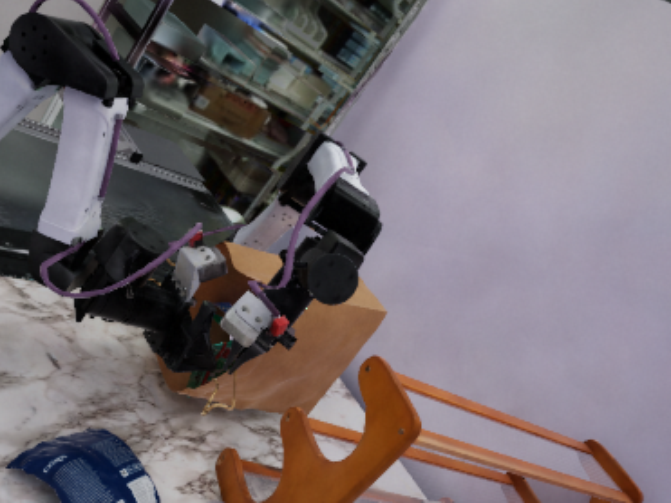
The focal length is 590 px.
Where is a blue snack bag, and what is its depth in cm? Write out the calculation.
Location: (96, 458)
Edge pixels: (9, 465), (142, 465)
Span in pixels = 142 - 9 = 133 px
Real span: about 14.4 cm
Depth = focal length * real span / span in pixels = 590 * 14.4 / 133 = 63.9 cm
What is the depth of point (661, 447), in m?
0.90
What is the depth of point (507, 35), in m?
1.21
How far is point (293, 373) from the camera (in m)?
0.91
